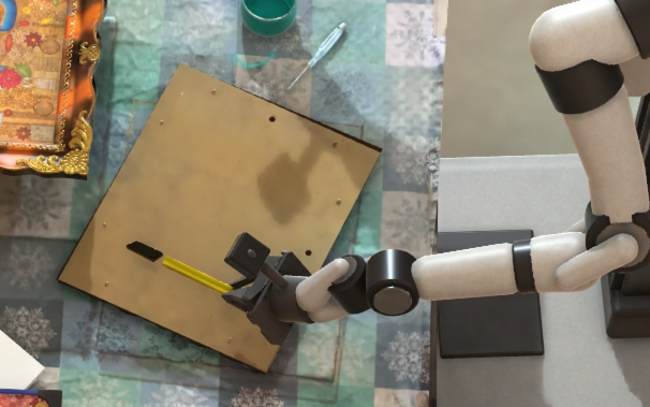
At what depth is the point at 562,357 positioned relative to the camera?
16.411 feet

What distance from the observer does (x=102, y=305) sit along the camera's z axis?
14.520 feet

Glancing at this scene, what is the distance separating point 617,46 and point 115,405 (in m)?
0.824

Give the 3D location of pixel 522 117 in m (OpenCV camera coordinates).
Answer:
(0.304, -0.132, 5.389)

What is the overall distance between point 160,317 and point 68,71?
337mm

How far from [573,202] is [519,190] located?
0.262ft

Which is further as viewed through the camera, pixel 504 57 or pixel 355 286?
pixel 504 57

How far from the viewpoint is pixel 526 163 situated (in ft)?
16.873

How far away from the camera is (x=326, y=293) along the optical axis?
423.7 centimetres

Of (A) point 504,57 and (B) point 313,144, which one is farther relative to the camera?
(A) point 504,57

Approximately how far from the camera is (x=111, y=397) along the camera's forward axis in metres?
4.369

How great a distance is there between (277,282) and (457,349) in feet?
2.554

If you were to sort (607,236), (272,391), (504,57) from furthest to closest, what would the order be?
(504,57), (272,391), (607,236)

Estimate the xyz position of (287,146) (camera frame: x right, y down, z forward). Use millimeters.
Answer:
(-48, -73, 4515)

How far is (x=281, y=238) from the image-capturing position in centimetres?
445.6

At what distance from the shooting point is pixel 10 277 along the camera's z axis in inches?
174.73

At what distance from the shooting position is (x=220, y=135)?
4519 mm
